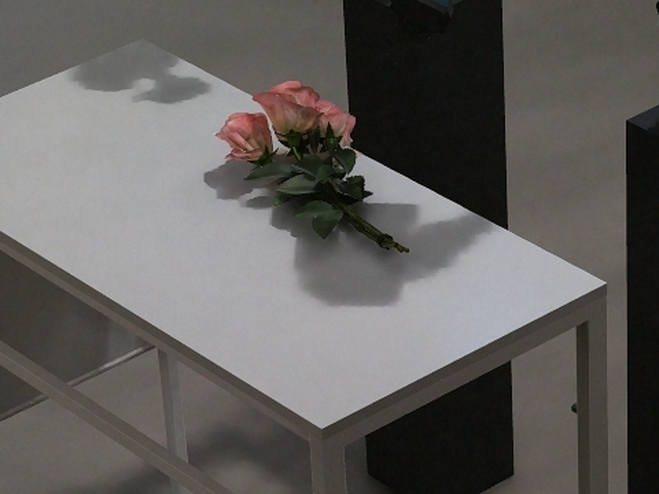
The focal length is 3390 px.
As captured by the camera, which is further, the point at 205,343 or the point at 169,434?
the point at 169,434

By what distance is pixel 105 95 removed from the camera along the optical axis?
3984mm

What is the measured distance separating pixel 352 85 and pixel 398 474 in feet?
1.864

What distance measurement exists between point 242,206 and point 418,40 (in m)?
0.339

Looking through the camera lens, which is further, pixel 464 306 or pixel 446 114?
pixel 446 114

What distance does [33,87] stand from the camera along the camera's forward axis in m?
4.010

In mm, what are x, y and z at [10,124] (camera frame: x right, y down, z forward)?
(-370, -142, 3934)

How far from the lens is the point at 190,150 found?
385.9 cm

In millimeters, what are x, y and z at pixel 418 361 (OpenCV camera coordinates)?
(90, 117, 3453)

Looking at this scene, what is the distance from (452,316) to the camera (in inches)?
138.75

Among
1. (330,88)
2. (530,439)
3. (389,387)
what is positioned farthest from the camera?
(330,88)

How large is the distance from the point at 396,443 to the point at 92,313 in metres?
0.506

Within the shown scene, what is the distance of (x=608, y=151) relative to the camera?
5322 millimetres

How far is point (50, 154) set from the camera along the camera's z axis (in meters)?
3.867

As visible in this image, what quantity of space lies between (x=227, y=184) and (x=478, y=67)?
54.9cm

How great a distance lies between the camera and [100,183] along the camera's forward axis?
3.803 m

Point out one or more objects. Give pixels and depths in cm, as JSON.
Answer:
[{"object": "pink rose bouquet", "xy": [312, 122], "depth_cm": 376.4}]

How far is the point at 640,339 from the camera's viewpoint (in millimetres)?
4004
